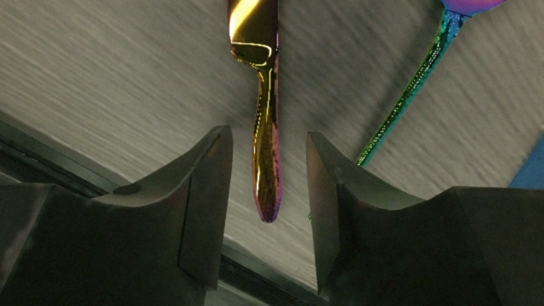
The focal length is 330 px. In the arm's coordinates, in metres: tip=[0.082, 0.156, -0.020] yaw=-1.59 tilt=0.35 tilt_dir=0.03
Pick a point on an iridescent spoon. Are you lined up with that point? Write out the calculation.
Iridescent spoon: pixel (466, 9)
Where the gripper would land: (267, 118)
Offset right in the image ≈ 0.066 m
Offset up in the image ≈ 0.049 m
Image right, in the arm's axes = (cos(yaw), sin(yaw)) = (cos(-1.59), sin(-1.59)) = (-0.019, -1.000)
Image up, in the arm's axes = (-sin(yaw), cos(yaw)) = (1.000, -0.019)
Move = offset right · image right + offset up · image up = 0.066 · (-0.019, -1.000) + 0.049 · (1.000, -0.019) = (0.048, -0.067) m
Goal = tip + move = (0.082, 0.156) + (0.048, -0.067) = (0.130, 0.089) m
Distance to move = √(0.048² + (-0.067)²) = 0.082 m
Lined up (within 0.02 m)? 0.082 ≥ 0.02, so no
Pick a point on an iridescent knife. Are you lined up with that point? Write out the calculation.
Iridescent knife: pixel (243, 25)
Where the gripper would land: (267, 118)
Offset right in the image ≈ -0.009 m
Offset up in the image ≈ 0.040 m
Image right, in the arm's axes = (cos(yaw), sin(yaw)) = (cos(-1.59), sin(-1.59)) = (-0.019, -1.000)
Image up, in the arm's axes = (-sin(yaw), cos(yaw)) = (1.000, -0.019)
Move = offset right · image right + offset up · image up = -0.009 · (-0.019, -1.000) + 0.040 · (1.000, -0.019) = (0.040, 0.008) m
Goal = tip + move = (0.082, 0.156) + (0.040, 0.008) = (0.122, 0.164) m
Distance to move = √(0.040² + 0.008²) = 0.041 m
Lined up (within 0.02 m)? 0.041 ≥ 0.02, so no
